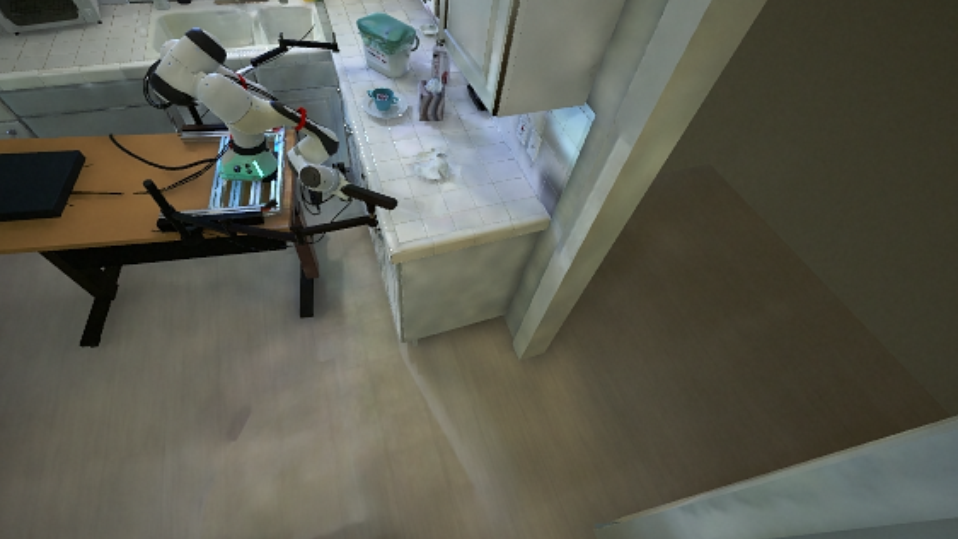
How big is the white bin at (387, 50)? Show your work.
Actual size ~ 25.1 cm
Edges: (359, 30), (408, 57)
Apparent size = sqrt((408 - 359)**2 + (57 - 30)**2) = 56 px
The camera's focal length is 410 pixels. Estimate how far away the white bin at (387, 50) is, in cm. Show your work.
Depth = focal length * actual size / apparent size = 410 * 25.1 / 56 = 183.8 cm
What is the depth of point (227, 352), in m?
2.105
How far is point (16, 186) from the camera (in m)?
1.516
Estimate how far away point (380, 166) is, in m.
1.675
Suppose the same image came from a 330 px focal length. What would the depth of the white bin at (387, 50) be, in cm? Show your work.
Depth = focal length * actual size / apparent size = 330 * 25.1 / 56 = 147.9 cm
